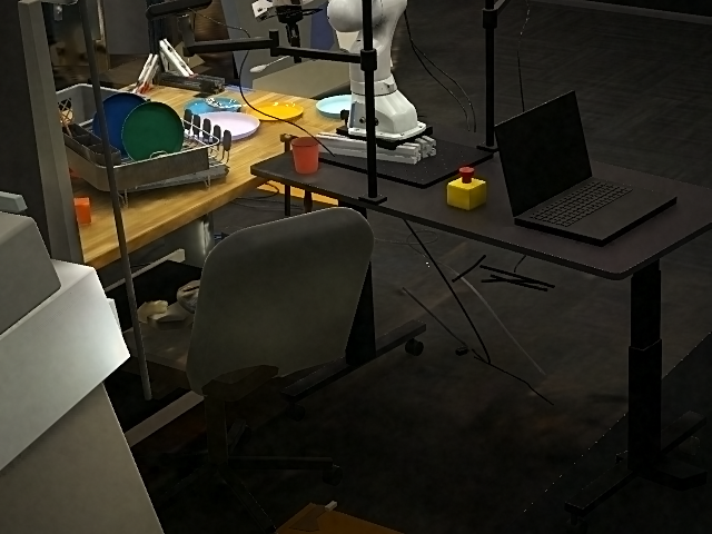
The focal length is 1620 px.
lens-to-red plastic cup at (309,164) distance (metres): 4.3
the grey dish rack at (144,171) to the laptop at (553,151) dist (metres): 1.1
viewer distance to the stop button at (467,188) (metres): 4.0
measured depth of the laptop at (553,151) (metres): 4.1
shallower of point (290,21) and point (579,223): point (579,223)
